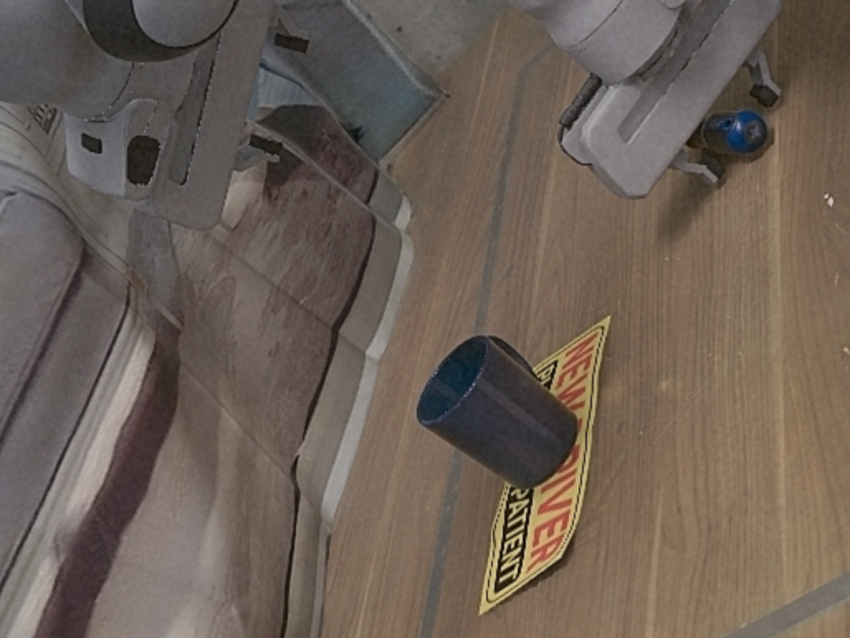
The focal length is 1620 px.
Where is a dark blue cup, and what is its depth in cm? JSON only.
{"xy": [505, 435], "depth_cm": 120.1}
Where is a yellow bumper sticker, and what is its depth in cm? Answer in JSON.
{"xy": [538, 538], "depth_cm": 119.7}
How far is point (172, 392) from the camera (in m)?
1.36
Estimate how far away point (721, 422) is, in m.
1.09
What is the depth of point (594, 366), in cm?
128.1
